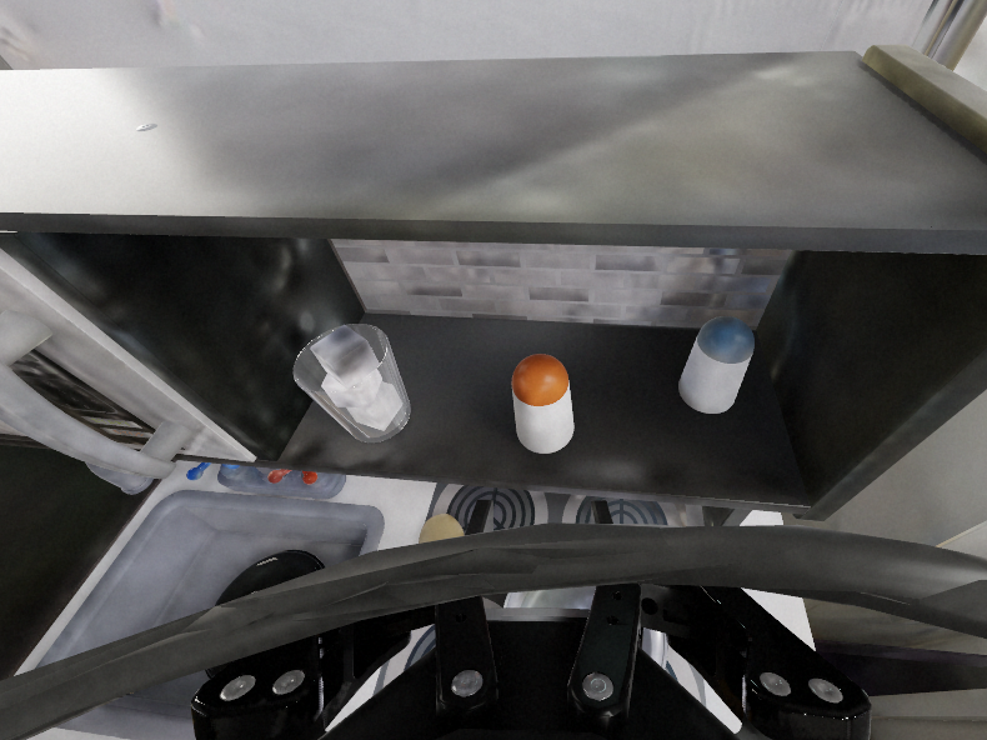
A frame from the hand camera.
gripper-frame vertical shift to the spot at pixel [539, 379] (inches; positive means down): -2.4
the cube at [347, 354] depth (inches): 8.1
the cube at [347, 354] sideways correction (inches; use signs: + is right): -3.8
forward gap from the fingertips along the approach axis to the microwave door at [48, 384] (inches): 0.7
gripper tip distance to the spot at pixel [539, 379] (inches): 2.5
